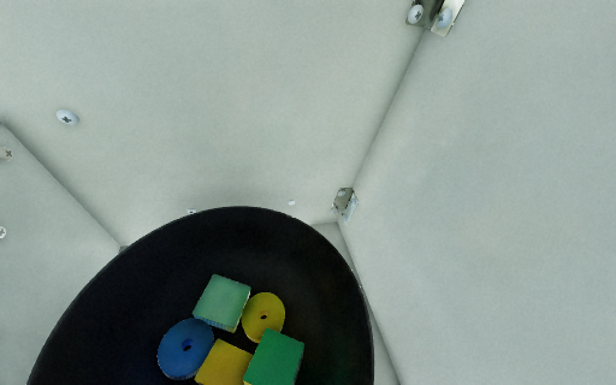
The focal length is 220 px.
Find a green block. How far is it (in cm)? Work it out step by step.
Location: (265, 369)
Edge pixels: (253, 354), (298, 373)
Span in the image = sqrt((298 - 253)**2 + (373 - 354)**2) = 49 px
Real span ~ 3.3 cm
Distance = focal length * real span / span in the image = 220 * 3.3 / 49 = 14.8 cm
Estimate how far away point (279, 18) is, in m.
0.12
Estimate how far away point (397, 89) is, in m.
0.16
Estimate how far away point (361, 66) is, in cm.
14.5
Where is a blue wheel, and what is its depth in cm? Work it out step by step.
Location: (193, 331)
Edge pixels: (163, 336), (204, 359)
Span in the image = sqrt((204 - 163)**2 + (359 - 336)**2) = 47 px
Real span ~ 3.4 cm
Distance = focal length * real span / span in the image = 220 * 3.4 / 47 = 15.9 cm
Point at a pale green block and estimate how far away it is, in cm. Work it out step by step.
Location: (217, 306)
Edge pixels: (202, 294), (242, 310)
Span in the image = sqrt((242 - 202)**2 + (310 - 294)**2) = 43 px
Real span ~ 3.4 cm
Distance = focal length * real span / span in the image = 220 * 3.4 / 43 = 17.4 cm
